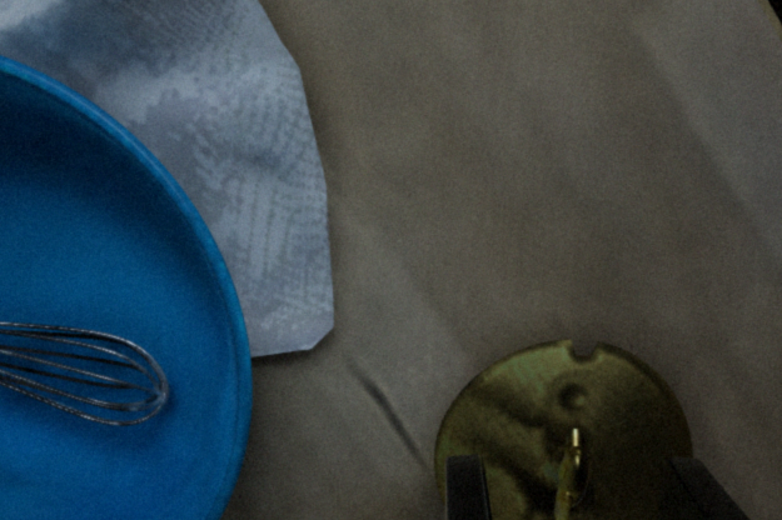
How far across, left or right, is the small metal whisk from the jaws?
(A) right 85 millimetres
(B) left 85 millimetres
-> B
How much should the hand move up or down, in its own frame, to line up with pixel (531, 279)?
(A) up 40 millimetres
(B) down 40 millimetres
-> A
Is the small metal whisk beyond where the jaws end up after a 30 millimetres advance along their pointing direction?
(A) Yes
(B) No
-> B
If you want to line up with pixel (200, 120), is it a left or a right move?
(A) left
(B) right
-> A
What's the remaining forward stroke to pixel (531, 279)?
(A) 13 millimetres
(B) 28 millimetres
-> B
